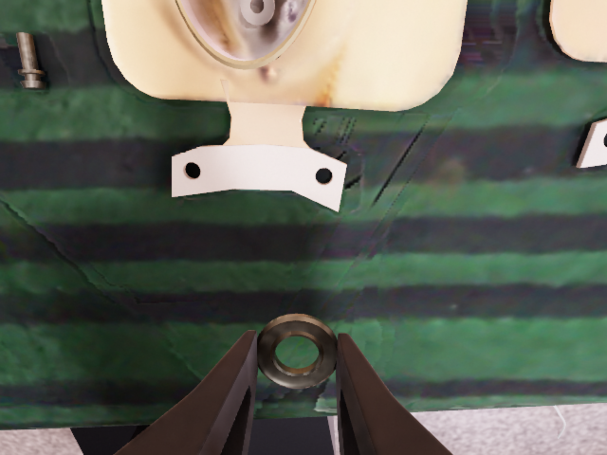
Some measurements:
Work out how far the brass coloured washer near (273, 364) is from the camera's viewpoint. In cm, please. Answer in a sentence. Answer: In this image, the depth of the brass coloured washer near (273, 364) is roughly 10.7 centimetres.
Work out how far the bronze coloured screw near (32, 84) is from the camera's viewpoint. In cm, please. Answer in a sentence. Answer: In this image, the depth of the bronze coloured screw near (32, 84) is roughly 13.5 centimetres.
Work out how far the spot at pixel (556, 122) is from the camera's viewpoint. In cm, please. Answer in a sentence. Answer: In this image, the depth of the spot at pixel (556, 122) is roughly 14.3 centimetres.
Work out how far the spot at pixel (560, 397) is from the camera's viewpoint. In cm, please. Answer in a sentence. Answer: In this image, the depth of the spot at pixel (560, 397) is roughly 19.0 centimetres.
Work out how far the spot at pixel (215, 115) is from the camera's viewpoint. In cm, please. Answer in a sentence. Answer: In this image, the depth of the spot at pixel (215, 115) is roughly 14.5 centimetres.
